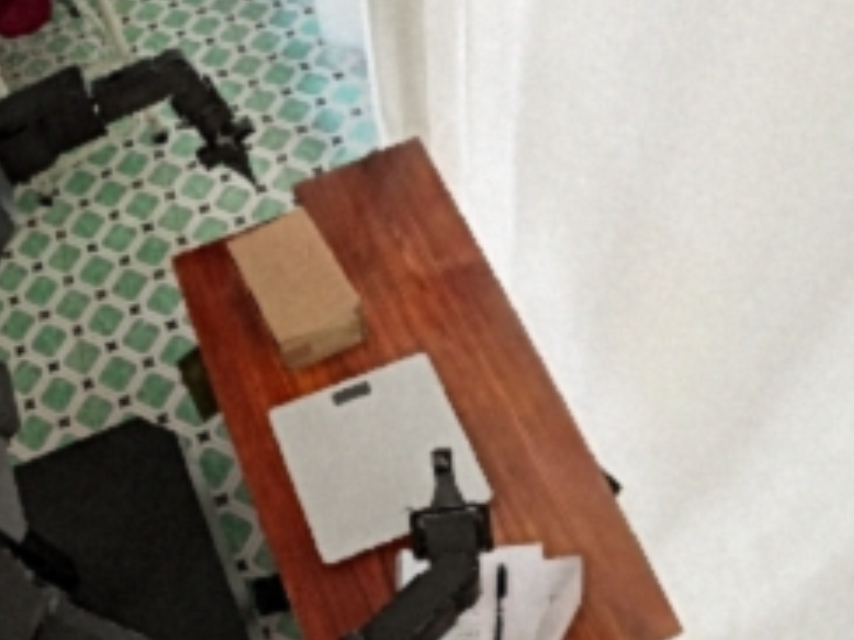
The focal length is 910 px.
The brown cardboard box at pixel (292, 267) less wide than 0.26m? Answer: Yep
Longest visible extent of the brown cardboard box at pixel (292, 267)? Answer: Along its longest axis, the brown cardboard box at pixel (292, 267) measures 0.23m.
